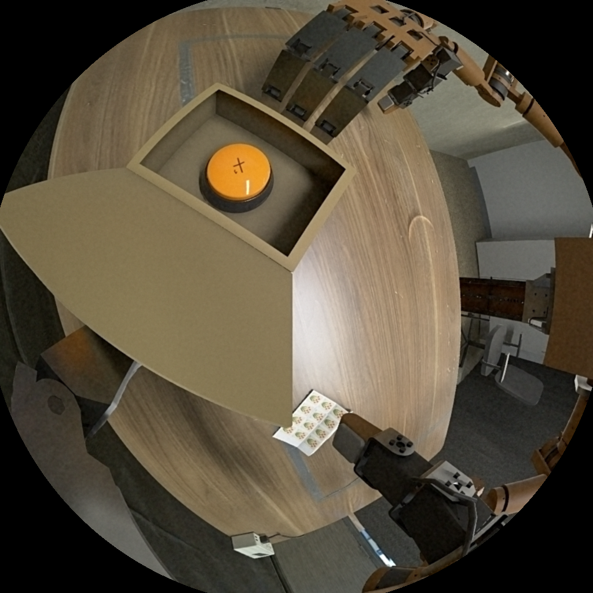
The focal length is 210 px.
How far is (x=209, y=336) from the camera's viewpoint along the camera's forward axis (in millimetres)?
84

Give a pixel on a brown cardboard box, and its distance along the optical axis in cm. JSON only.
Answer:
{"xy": [117, 246], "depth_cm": 7.7}

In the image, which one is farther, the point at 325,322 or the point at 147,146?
the point at 325,322

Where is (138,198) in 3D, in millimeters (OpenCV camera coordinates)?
(-117, -73, 116)

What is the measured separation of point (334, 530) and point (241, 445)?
1.719 metres

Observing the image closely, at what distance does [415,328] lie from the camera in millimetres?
350

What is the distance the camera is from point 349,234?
286mm

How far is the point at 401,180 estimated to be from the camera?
1.022 feet

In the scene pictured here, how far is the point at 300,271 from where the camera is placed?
0.879ft

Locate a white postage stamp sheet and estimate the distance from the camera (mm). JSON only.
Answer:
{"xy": [300, 433], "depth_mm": 288}

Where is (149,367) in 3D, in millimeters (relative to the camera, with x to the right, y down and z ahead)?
(-48, 23, 56)

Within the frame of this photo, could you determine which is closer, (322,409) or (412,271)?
(322,409)

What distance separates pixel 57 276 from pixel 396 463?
18.2 cm

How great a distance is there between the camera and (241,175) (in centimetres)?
19.2

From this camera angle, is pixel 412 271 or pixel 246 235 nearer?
pixel 246 235

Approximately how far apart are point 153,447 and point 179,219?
13.15 inches

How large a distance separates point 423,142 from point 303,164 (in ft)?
1.099

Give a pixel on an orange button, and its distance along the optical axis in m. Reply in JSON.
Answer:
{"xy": [250, 181], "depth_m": 0.198}

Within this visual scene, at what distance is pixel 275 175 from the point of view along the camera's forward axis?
0.793ft

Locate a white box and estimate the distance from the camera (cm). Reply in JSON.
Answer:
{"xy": [252, 534], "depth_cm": 28.6}

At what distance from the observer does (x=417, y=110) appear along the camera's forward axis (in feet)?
2.673
